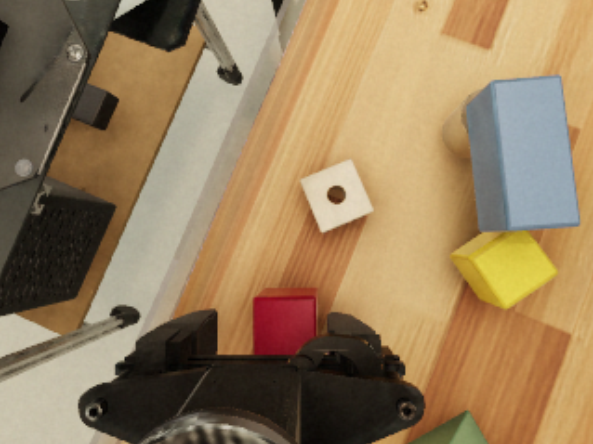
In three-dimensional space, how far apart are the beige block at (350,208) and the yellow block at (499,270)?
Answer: 7.3 centimetres
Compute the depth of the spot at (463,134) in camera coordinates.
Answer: 16.9 centimetres
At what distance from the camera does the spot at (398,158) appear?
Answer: 19.7 centimetres
